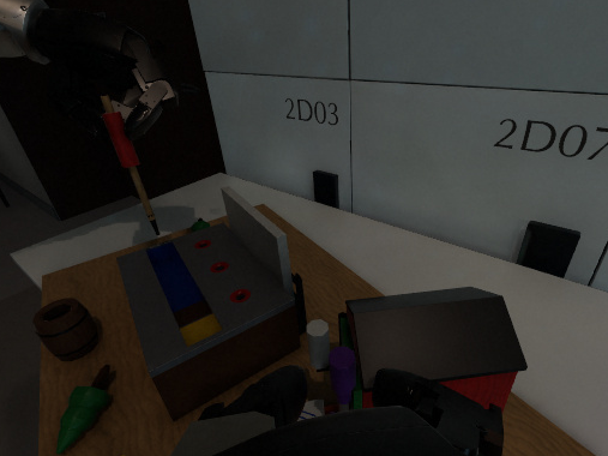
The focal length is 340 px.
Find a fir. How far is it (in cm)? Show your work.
Pixel: (80, 412)
Opposite edges: (68, 398), (95, 418)
Size in pixels = sqrt((95 - 68)^2 + (418 - 398)^2) = 34 px
Physical size ≈ 2.8 cm
Distance from the camera = focal length * physical size / size in pixels = 340 * 2.8 / 34 = 28.0 cm
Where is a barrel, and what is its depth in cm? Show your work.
Pixel: (50, 324)
Opposite edges: (50, 302), (82, 356)
Size in pixels = sqrt((82 - 50)^2 + (356 - 302)^2) = 63 px
Physical size ≈ 6.2 cm
Distance from the camera = focal length * physical size / size in pixels = 340 * 6.2 / 63 = 33.5 cm
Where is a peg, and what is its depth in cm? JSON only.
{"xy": [342, 369], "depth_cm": 17.4}
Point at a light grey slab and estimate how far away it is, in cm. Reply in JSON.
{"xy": [256, 240], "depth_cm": 34.8}
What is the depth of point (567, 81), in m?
0.369
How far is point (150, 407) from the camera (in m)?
0.293
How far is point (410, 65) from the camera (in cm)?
46.1
